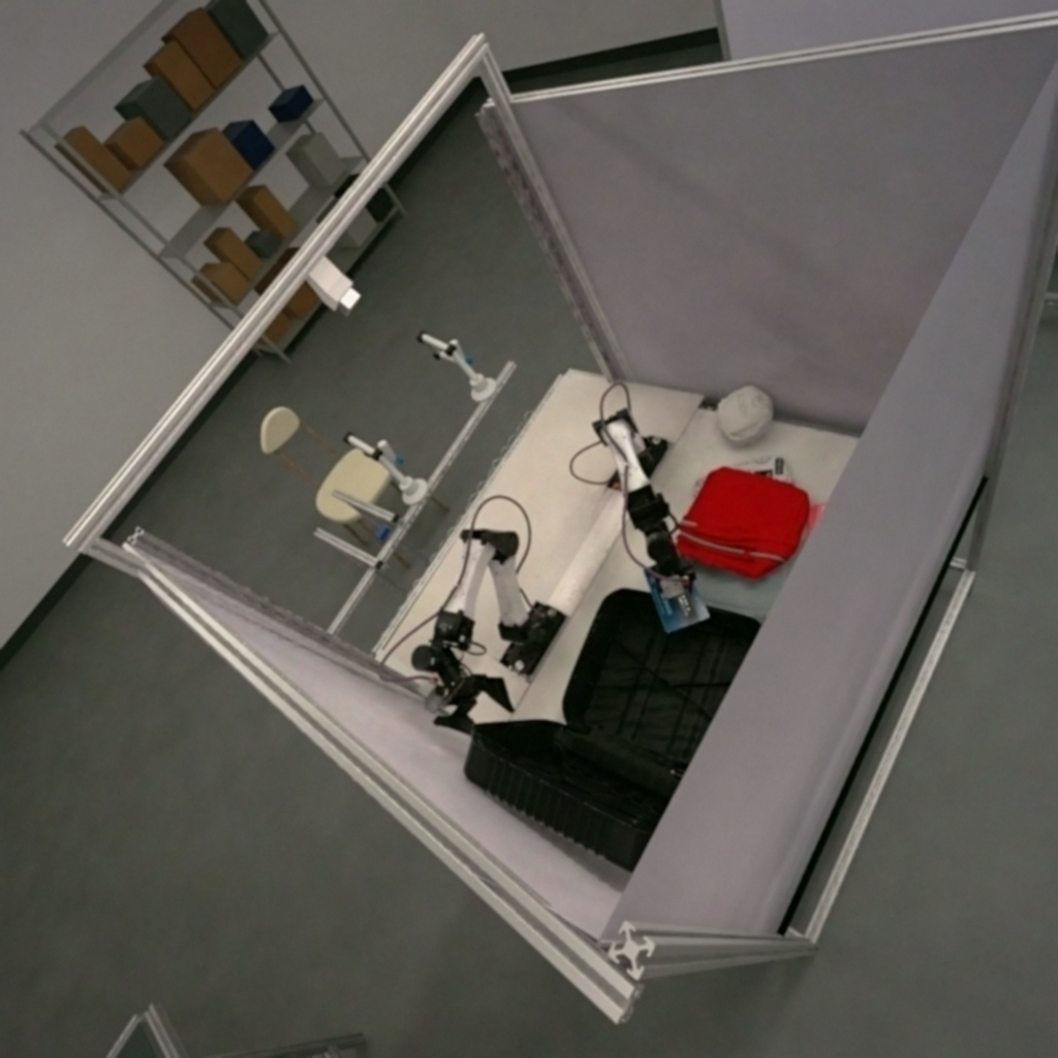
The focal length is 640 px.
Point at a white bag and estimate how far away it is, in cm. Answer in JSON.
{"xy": [738, 422], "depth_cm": 176.4}
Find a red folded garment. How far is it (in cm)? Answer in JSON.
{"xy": [715, 523], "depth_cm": 166.0}
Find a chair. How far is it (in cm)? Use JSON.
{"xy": [369, 474], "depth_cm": 305.5}
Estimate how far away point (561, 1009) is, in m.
2.008
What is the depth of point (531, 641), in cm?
171.9
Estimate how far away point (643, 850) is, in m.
1.012
